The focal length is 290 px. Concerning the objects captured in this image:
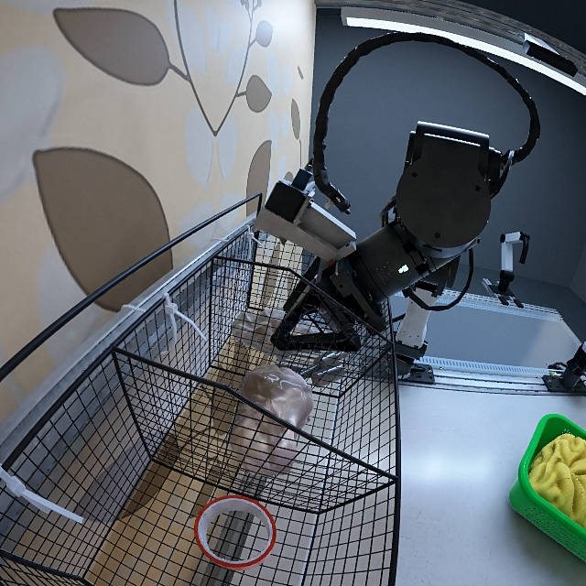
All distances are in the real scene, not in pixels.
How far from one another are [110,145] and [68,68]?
0.058 m

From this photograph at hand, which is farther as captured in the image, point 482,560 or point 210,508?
point 482,560

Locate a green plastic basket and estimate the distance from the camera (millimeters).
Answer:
(550, 431), 432 millimeters

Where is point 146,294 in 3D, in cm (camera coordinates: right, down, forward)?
(-10.6, 0.1, 19.5)

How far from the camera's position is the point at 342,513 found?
0.468ft

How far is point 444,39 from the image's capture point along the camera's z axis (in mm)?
137

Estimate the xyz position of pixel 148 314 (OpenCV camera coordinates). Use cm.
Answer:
(-8.0, 1.2, 14.9)

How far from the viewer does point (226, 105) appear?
0.867 ft

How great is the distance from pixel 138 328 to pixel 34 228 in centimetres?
8.5

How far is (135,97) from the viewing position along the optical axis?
0.142 m

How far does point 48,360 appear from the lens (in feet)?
0.383

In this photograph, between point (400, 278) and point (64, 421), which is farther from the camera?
point (400, 278)

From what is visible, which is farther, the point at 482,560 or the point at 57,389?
the point at 482,560

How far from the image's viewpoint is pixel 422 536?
34.2cm

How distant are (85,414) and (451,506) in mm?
587

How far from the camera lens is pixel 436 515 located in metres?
0.375

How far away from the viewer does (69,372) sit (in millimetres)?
121

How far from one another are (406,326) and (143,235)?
51.6 cm
